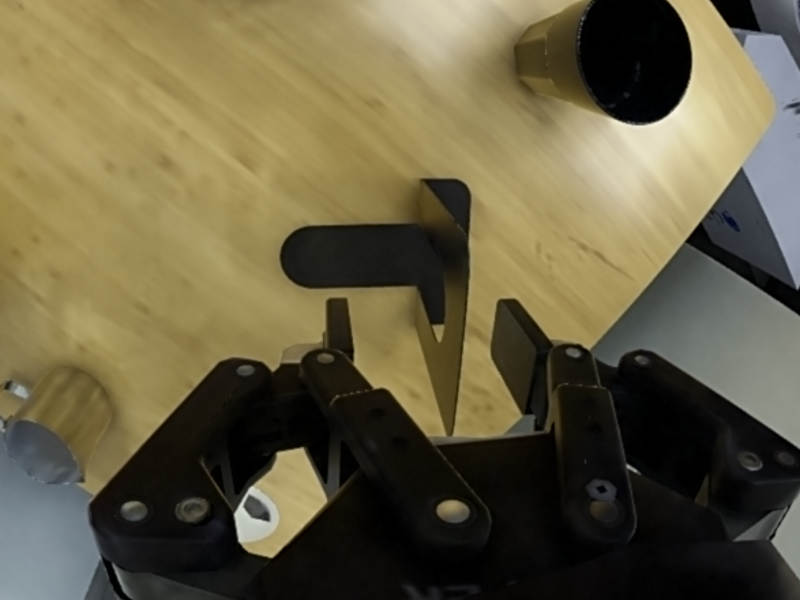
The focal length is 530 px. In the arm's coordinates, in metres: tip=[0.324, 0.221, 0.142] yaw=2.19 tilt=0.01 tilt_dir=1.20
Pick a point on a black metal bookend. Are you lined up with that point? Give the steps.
Black metal bookend: at (440, 278)
Where the gripper would land: (369, 187)
Error right in the picture ≈ 0.058 m
Error up in the picture ≈ -0.070 m
Picture right, in the arm's axes = (cos(yaw), sin(yaw)) = (cos(2.19), sin(2.19)) = (-0.580, 0.814)
Picture up, in the arm's axes = (-sin(yaw), cos(yaw)) = (-0.814, -0.580)
Move = error right × picture right + error up × picture up = 0.058 × (-0.580, 0.814) + (-0.070) × (-0.814, -0.580) = (0.023, 0.088) m
Target = tip + move = (0.324, 0.221) + (0.023, 0.088) = (0.347, 0.309) m
Distance to move = √(0.023² + 0.088²) = 0.091 m
Lined up (within 0.02 m)? 0.091 ≥ 0.02, so no
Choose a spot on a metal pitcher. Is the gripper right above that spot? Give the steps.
Metal pitcher: at (81, 416)
Where the gripper would land: (369, 187)
Error right in the picture ≈ -0.235 m
Error up in the picture ≈ -0.178 m
Picture right, in the arm's axes = (cos(yaw), sin(yaw)) = (cos(2.19), sin(2.19)) = (-0.580, 0.814)
Picture up, in the arm's axes = (-sin(yaw), cos(yaw)) = (-0.814, -0.580)
Move = error right × picture right + error up × picture up = -0.235 × (-0.580, 0.814) + (-0.178) × (-0.814, -0.580) = (0.281, -0.088) m
Target = tip + move = (0.324, 0.221) + (0.281, -0.088) = (0.605, 0.133) m
Distance to move = √(0.281² + (-0.088)²) = 0.294 m
Lined up (within 0.02 m)? 0.294 ≥ 0.02, so no
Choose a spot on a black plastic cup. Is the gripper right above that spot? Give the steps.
Black plastic cup: at (605, 60)
Where the gripper would land: (369, 187)
Error right in the picture ≈ 0.157 m
Error up in the picture ≈ 0.105 m
Picture right, in the arm's axes = (cos(yaw), sin(yaw)) = (cos(2.19), sin(2.19)) = (-0.580, 0.814)
Picture up, in the arm's axes = (-sin(yaw), cos(yaw)) = (-0.814, -0.580)
Move = error right × picture right + error up × picture up = 0.157 × (-0.580, 0.814) + 0.105 × (-0.814, -0.580) = (-0.177, 0.067) m
Target = tip + move = (0.324, 0.221) + (-0.177, 0.067) = (0.147, 0.288) m
Distance to move = √((-0.177)² + 0.067²) = 0.189 m
Lined up (within 0.02 m)? 0.189 ≥ 0.02, so no
